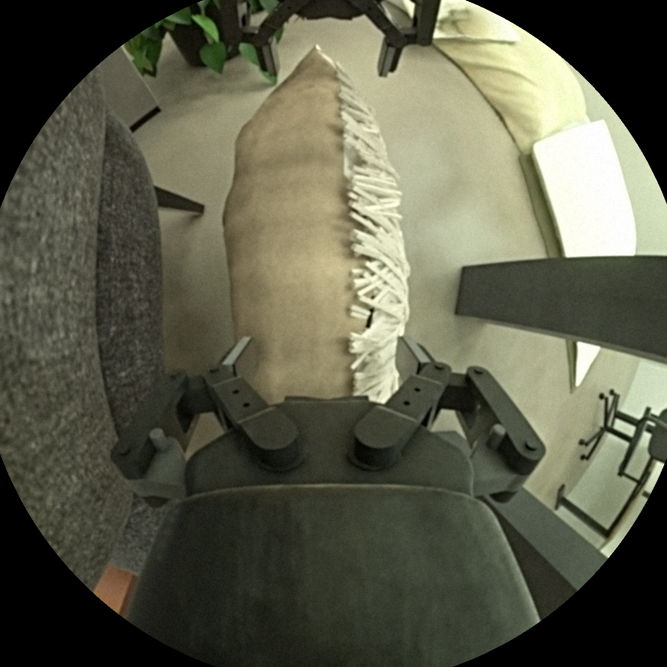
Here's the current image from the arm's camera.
By how much does the camera's distance to the point at [578, 246] exceed its distance to the point at [234, 225], in centimetres?
Answer: It's 43.3 cm deeper.
What depth would a depth sensor at the camera report for the point at [426, 131], in centimetres?
Answer: Estimated at 52.7 cm.
What's the camera's distance to the point at [469, 239], in centimetres?
Answer: About 60.2 cm from the camera.
Tell me the distance between the point at [469, 239] and the point at [368, 205]. (Unit: centimetres)
Answer: Roughly 63.1 cm in a straight line.
